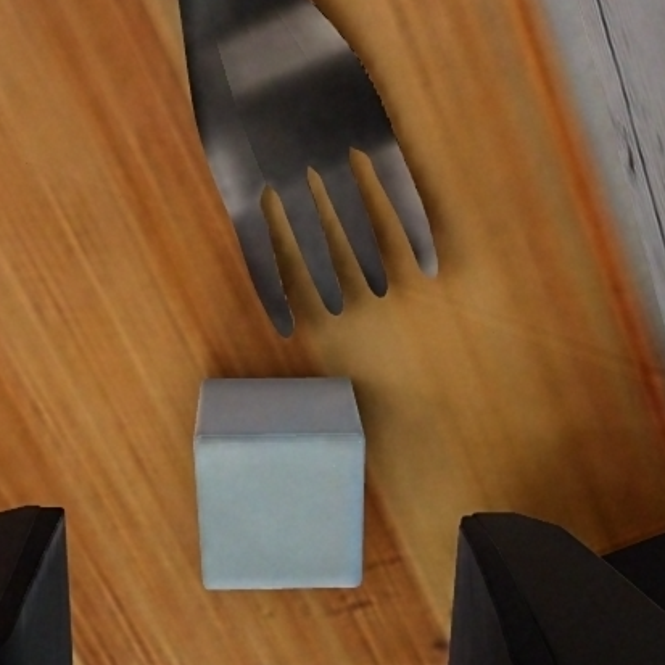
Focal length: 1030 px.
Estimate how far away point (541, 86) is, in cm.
14.5
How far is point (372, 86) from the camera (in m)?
0.143
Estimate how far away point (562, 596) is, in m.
0.099
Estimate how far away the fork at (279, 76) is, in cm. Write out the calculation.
Physical span ≈ 2.3 cm
Edges: (193, 109), (352, 49)
Apparent span = √((352 − 193)² + (109 − 49)²) = 170 px
Depth = focal length × physical span ÷ apparent span = 1030 × 2.3 ÷ 170 = 13.9 cm
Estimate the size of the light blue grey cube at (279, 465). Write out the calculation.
Physical span ≈ 3.2 cm
Edges: (278, 378), (281, 589)
Apparent span = √((281 − 278)² + (589 − 378)²) = 211 px
